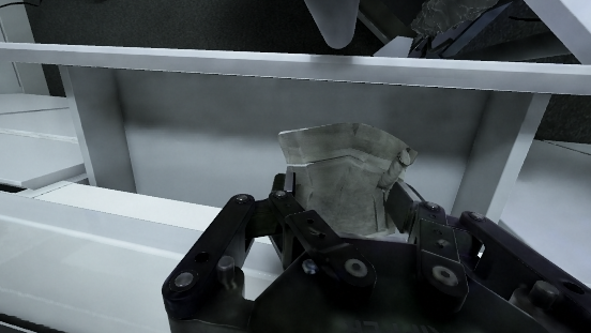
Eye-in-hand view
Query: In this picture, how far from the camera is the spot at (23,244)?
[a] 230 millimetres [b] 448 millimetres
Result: [a]
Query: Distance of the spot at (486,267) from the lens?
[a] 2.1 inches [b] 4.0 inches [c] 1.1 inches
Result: [b]
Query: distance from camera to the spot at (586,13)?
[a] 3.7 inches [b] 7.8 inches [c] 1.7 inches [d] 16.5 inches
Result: [b]
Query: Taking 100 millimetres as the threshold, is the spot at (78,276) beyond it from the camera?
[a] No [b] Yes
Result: [b]
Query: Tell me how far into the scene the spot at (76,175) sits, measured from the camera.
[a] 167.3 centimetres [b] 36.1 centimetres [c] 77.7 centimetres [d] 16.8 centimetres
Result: [b]
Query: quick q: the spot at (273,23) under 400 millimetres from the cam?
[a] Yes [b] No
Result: [b]
